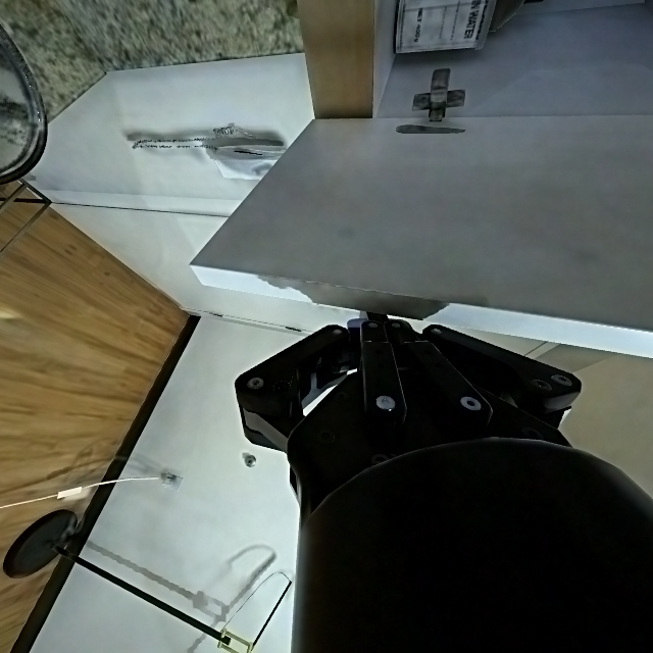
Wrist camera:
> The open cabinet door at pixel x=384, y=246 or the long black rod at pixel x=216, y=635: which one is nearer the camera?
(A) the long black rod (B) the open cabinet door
(B) the open cabinet door
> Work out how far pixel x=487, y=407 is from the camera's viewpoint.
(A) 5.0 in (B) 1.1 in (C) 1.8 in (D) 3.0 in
(D) 3.0 in
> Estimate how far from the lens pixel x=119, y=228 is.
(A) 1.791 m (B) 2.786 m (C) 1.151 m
(C) 1.151 m
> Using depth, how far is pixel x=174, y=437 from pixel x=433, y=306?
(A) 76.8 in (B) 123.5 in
(A) 76.8 in
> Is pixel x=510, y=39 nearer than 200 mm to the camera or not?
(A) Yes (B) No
(B) No
